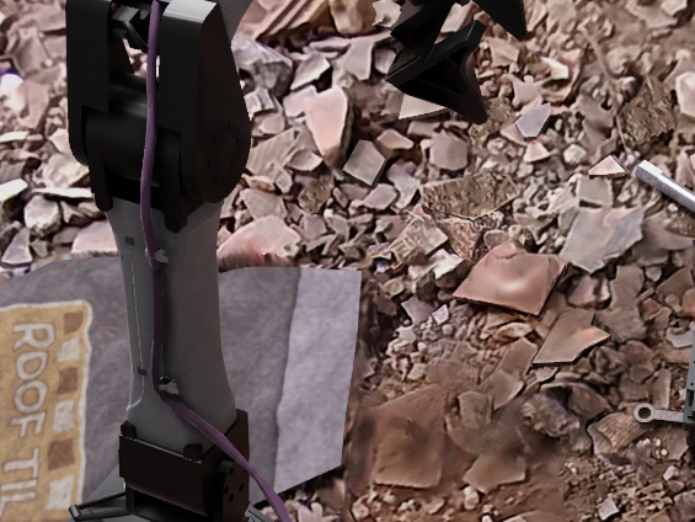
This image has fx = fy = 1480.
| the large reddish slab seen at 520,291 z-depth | 1.31 metres. |
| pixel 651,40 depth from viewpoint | 1.45 metres. |
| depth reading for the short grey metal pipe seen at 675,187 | 1.34 metres. |
